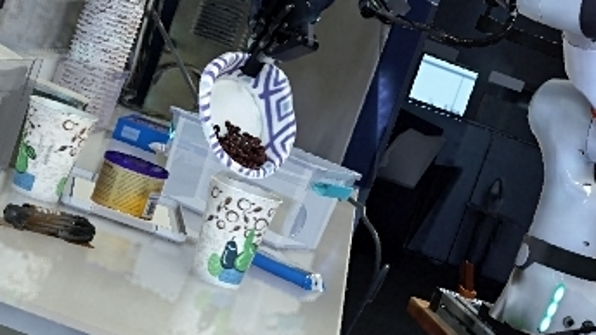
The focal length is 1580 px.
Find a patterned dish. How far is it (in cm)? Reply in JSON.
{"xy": [262, 106], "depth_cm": 191.5}
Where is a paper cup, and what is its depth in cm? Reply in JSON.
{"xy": [226, 262], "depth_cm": 181.2}
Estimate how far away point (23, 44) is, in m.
2.53
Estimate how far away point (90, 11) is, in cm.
277.4
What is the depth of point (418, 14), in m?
3.48
